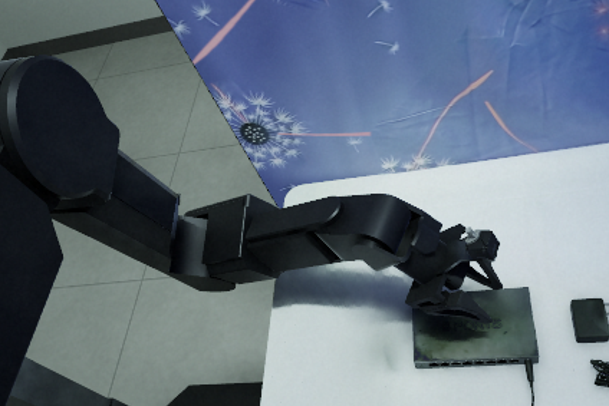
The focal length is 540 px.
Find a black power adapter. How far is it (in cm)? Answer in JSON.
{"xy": [591, 312], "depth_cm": 68.7}
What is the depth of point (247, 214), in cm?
72.0
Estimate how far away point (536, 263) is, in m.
0.764
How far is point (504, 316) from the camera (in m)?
0.706
